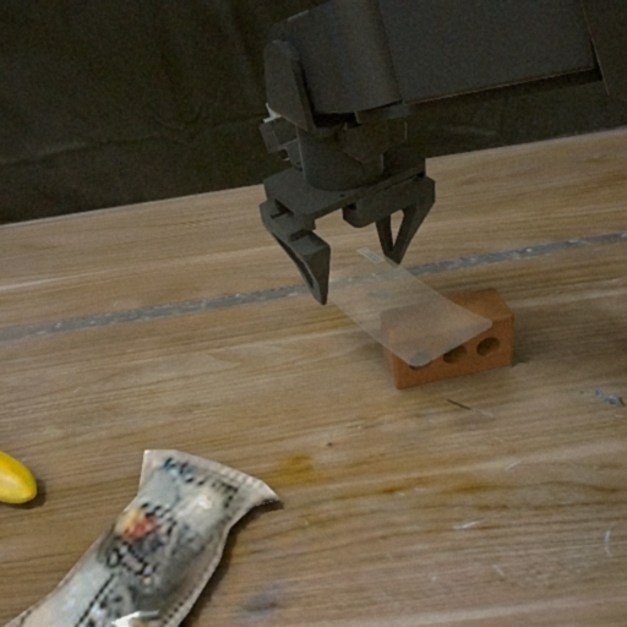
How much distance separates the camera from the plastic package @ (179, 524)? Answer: 44.0 cm
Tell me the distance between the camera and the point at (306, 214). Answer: 43.1 cm
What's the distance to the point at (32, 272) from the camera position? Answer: 78.5 cm
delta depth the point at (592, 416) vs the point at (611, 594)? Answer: 10.7 cm
